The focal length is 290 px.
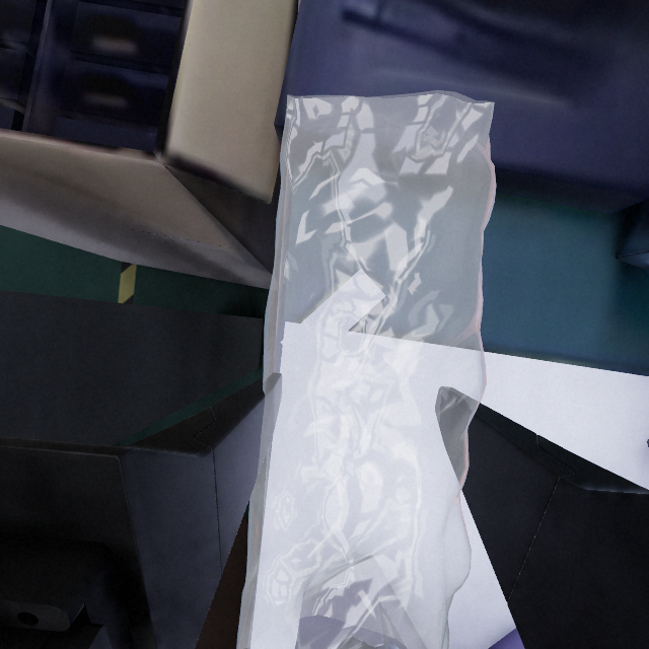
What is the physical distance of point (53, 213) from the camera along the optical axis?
369mm

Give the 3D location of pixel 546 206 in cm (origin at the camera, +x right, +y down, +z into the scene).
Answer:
(12.5, -6.6, 16.5)

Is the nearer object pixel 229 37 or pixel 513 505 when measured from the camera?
pixel 513 505

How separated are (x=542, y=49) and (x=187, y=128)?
7.82 inches

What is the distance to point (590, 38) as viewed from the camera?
14.8 cm

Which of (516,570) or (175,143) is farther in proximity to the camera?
(175,143)

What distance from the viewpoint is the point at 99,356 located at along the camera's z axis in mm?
263

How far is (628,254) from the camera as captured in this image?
0.155 m

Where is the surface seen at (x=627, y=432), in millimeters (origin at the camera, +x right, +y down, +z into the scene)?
(163, 58, 158)

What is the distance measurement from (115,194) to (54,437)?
0.201 m

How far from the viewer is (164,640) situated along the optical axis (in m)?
0.049

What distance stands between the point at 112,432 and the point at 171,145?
0.874 feet

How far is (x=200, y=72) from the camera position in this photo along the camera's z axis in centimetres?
17.8

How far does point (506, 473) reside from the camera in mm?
70

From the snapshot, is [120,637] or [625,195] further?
[625,195]

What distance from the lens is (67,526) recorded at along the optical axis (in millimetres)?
39

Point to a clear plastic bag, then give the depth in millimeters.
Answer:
(374, 166), 77 millimeters

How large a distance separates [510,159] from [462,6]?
88 mm
